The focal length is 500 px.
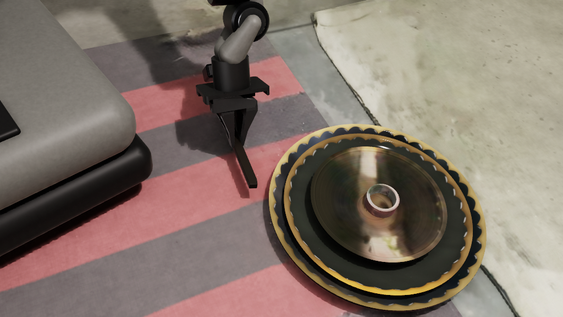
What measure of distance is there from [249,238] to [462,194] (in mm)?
355

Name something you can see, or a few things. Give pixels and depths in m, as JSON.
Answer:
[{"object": "small plate", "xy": [423, 200], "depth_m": 0.801}, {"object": "thin black bar", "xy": [248, 176], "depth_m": 0.771}, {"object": "small ring", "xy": [368, 201], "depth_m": 0.781}]

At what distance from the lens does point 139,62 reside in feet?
3.192

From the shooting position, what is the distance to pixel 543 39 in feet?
3.866

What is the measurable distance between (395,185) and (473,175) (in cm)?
16.5

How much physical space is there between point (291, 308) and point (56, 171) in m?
0.356

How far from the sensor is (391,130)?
2.934ft

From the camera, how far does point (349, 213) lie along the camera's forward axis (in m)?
0.779

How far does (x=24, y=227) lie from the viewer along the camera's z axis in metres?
0.626

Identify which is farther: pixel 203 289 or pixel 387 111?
pixel 387 111

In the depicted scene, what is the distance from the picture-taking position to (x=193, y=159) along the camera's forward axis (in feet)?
2.749

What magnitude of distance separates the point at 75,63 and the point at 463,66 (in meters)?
0.787

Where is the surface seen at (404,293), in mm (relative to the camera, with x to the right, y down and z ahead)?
(171, 187, 695)

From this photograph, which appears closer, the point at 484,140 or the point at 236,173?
the point at 236,173

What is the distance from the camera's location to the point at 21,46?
26.64 inches

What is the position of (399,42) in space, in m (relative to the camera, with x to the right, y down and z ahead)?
(0.261, -0.256, 1.106)

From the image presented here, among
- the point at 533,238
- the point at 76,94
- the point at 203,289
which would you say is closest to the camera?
the point at 76,94

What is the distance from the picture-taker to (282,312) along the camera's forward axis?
689mm
